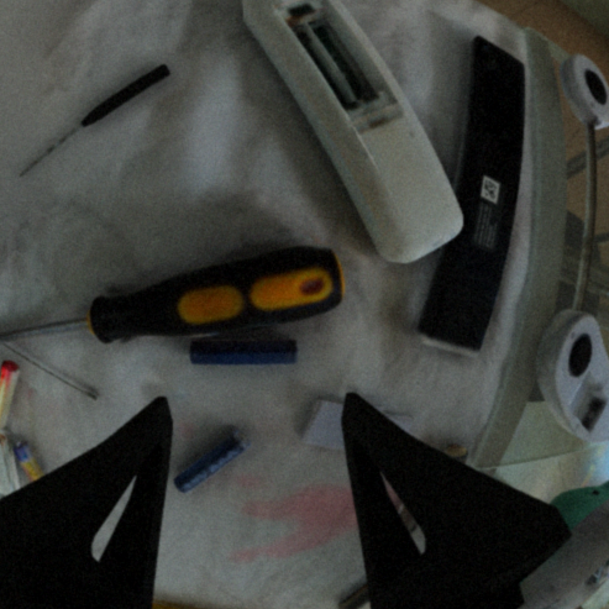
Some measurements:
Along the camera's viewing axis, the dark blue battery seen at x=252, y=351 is 13 cm out.
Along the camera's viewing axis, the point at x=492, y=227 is 14 cm out.
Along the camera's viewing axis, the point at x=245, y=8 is 10 cm out.
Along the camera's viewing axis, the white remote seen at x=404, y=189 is 12 cm out.
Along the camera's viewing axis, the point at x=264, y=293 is 11 cm out.
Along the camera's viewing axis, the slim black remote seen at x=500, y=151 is 13 cm out.
